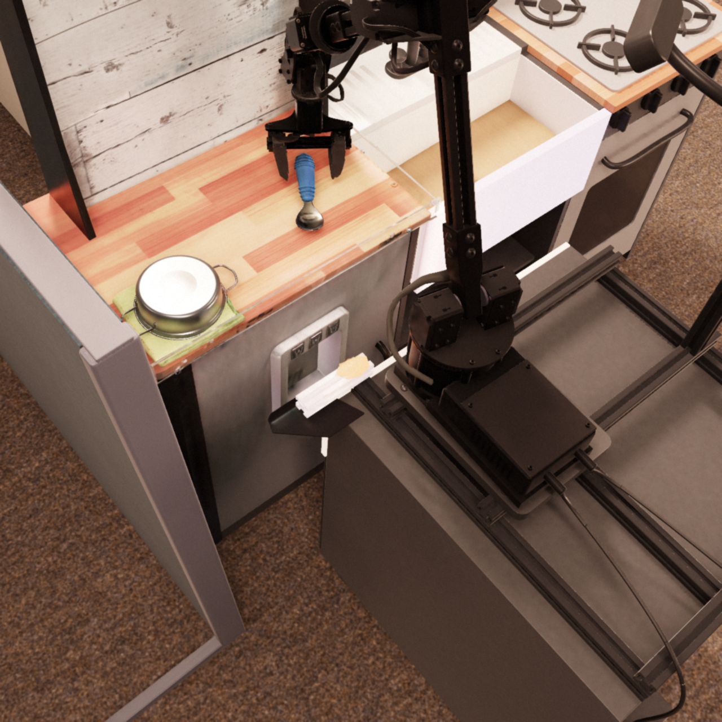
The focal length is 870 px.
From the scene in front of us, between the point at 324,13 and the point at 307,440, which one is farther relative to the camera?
the point at 307,440

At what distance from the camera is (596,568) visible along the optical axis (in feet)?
2.767

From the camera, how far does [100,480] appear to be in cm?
132.1

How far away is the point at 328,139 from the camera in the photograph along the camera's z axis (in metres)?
1.007

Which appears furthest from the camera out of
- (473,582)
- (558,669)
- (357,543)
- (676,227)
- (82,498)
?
(676,227)

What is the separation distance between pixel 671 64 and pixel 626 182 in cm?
80.1

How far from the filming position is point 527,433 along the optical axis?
790 millimetres

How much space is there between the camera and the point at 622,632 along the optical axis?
81.0 centimetres

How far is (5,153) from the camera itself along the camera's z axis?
1.791m

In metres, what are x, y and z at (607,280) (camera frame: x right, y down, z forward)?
(0.291, -0.096, 1.032)

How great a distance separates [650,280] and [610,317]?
29.26 inches

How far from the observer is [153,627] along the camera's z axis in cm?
126.6

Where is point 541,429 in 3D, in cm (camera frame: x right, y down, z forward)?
(16.4, 6.2, 79.3)

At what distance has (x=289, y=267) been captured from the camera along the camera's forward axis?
977mm

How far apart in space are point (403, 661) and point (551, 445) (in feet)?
1.987

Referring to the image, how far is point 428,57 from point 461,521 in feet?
1.438

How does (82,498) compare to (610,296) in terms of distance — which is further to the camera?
(82,498)
